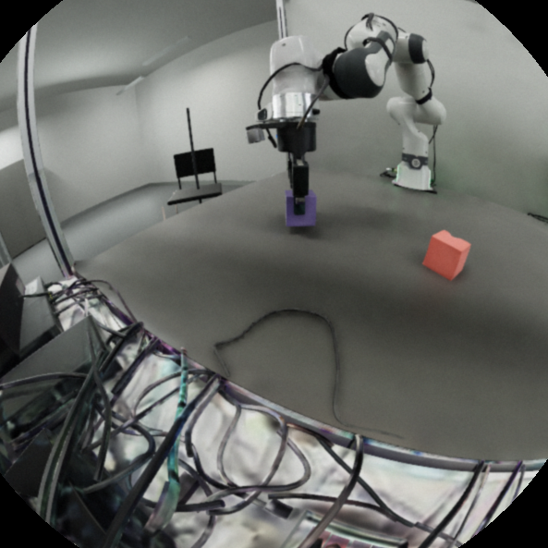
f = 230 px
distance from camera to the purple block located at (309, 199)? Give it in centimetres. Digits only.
42.8
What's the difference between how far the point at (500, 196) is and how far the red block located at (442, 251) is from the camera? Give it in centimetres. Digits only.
42.7
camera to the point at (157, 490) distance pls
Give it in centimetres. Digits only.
11.5
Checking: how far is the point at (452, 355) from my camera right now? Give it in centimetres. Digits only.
19.9
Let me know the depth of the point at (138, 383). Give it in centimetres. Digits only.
20.6
